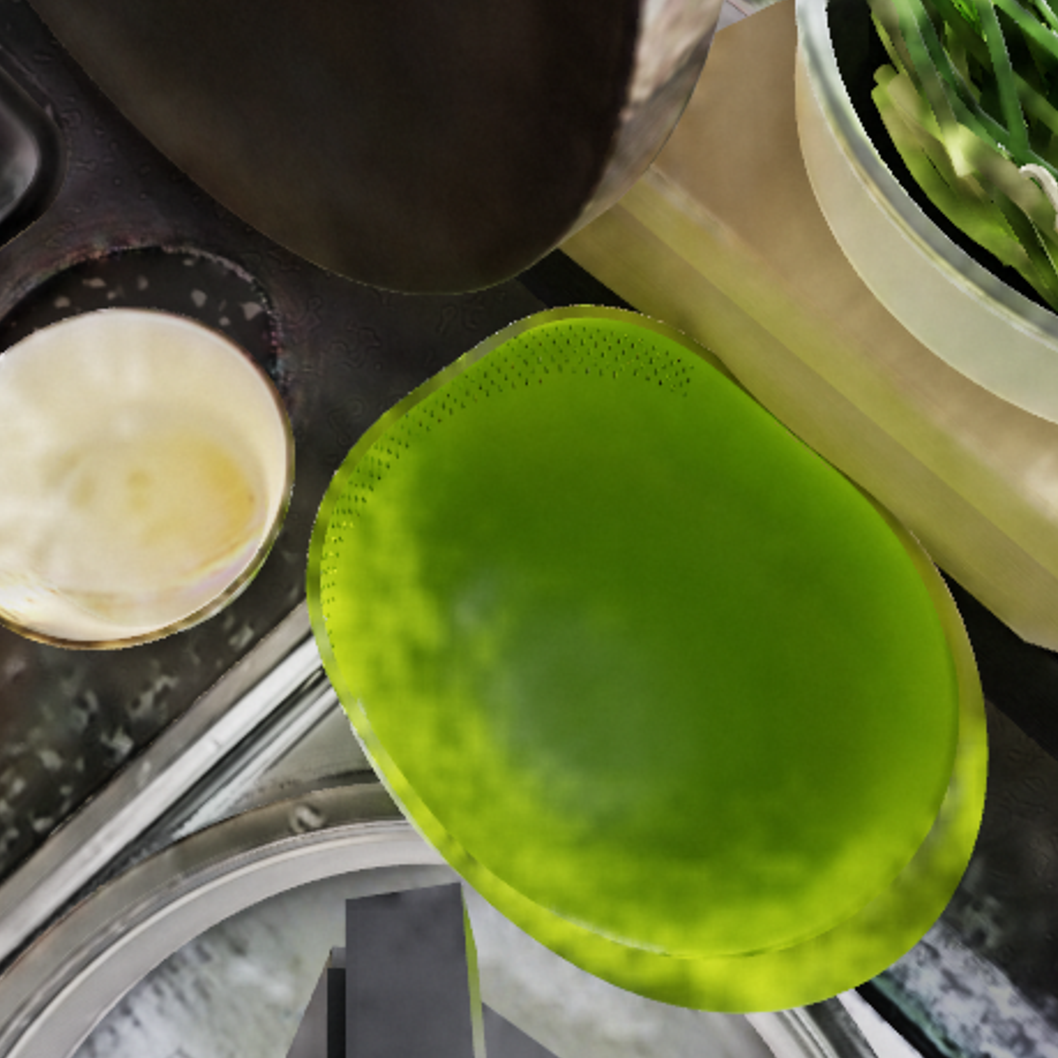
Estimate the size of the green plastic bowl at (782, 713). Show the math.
Physical size ≈ 22.6 cm
Edges: (372, 424), (933, 924)
Size in the image = sqrt((933 - 372)^2 + (924 - 424)^2) = 751 px
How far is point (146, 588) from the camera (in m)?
0.501
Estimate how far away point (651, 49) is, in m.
0.320
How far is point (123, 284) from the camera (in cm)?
55.2
